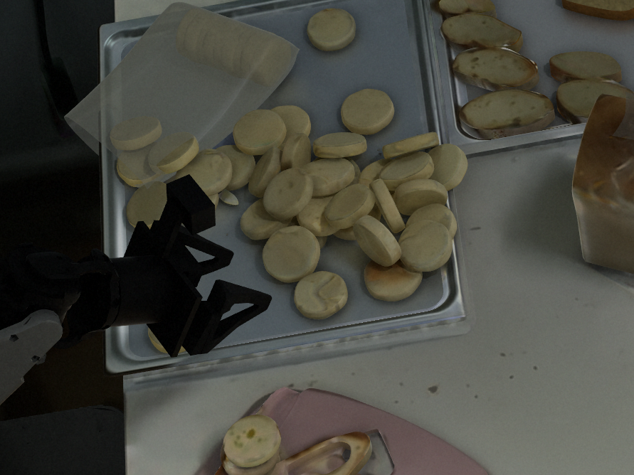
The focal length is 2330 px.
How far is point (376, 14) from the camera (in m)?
2.412
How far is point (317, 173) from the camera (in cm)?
224.8
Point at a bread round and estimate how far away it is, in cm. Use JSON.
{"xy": [418, 254], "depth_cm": 216.9}
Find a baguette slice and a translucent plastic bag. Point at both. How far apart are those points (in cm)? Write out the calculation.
Baguette slice: at (511, 71), depth ≈ 230.4 cm
Translucent plastic bag: at (163, 97), depth ≈ 233.8 cm
Offset across the image ≈ 34.7 cm
Depth offset = 233.8 − 230.4 = 3.4 cm
Distance = √(offset across the image² + depth offset²) = √(34.7² + 3.4²) = 34.9 cm
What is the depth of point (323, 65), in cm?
238.3
